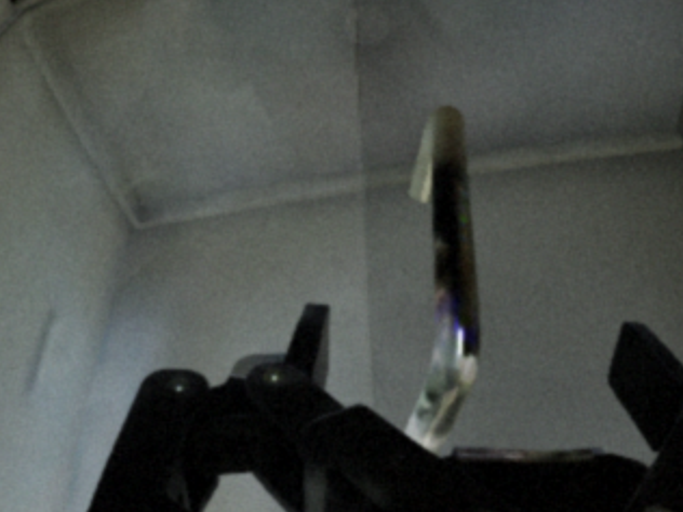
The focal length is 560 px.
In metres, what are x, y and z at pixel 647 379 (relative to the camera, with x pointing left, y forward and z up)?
(-0.080, 0.129, -0.033)

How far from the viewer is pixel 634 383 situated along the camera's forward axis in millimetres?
137

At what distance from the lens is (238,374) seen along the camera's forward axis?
0.121 metres

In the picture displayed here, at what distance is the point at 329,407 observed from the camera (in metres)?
0.101

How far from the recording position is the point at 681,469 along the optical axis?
0.076 metres

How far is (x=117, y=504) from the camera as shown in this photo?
7.3cm

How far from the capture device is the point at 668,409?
0.381ft

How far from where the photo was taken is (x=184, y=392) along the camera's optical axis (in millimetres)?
104

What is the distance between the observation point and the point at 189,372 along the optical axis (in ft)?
0.362

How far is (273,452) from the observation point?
111 mm
